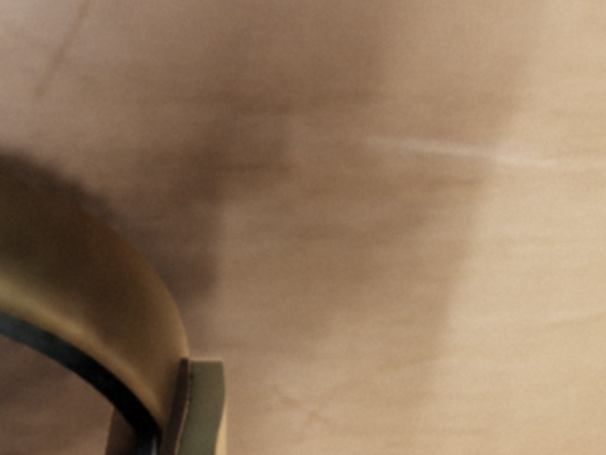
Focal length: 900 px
point (539, 150) / point (321, 0) distance (m) = 0.050
farther object (point (539, 150) | point (605, 394)) = point (605, 394)
lens-to-point (41, 273) distance (m) = 0.107
Euclidean distance point (605, 394) to point (126, 42) (m) = 0.131
farther item, point (126, 42) vs point (332, 184) = point (332, 184)
distance point (215, 233) to point (332, 184) (m) = 0.022
point (321, 0) distance from viewpoint (m) = 0.139
